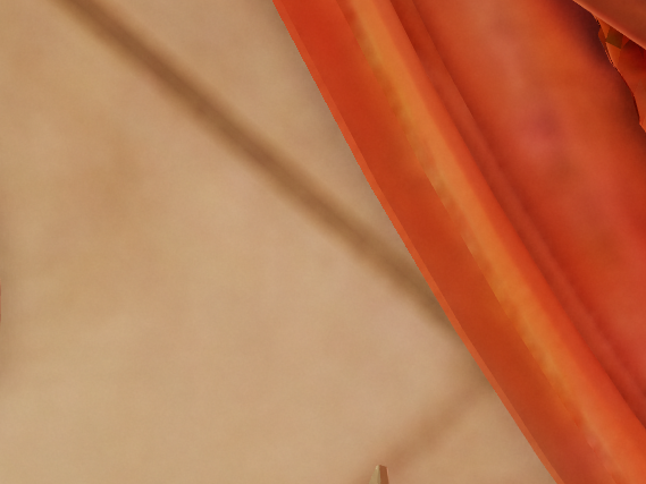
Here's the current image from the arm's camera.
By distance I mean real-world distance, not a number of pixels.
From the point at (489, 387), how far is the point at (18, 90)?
3.2 inches
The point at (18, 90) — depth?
6.2 inches
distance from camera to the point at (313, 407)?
6.9 inches
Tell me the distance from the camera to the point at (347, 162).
6.3 inches
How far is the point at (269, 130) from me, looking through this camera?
6.3 inches
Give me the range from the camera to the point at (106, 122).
6.2 inches
